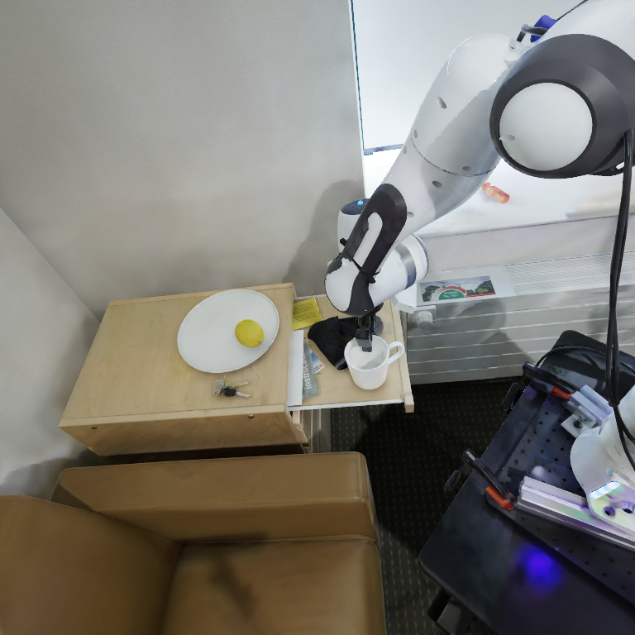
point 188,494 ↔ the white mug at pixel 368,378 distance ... 44.9 cm.
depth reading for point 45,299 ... 125.2 cm.
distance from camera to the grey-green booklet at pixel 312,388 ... 100.5 cm.
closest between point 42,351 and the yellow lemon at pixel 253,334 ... The yellow lemon at pixel 253,334.
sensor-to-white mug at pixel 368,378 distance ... 92.6 cm.
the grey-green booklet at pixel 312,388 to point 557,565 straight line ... 55.7 cm.
